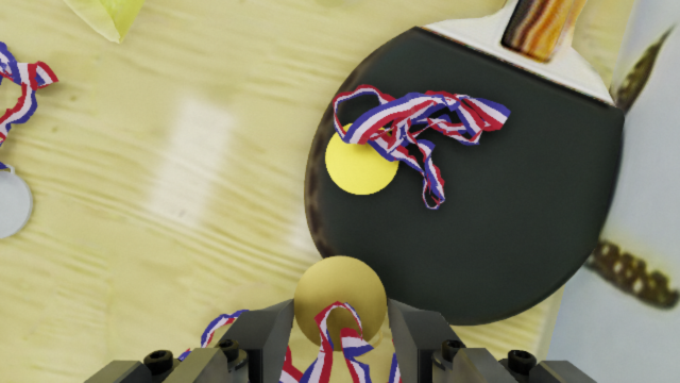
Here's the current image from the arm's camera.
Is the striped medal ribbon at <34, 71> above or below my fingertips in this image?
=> above
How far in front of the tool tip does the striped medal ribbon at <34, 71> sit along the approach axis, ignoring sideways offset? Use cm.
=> 3.7
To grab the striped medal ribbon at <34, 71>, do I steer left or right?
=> left
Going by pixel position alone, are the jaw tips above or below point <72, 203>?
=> below
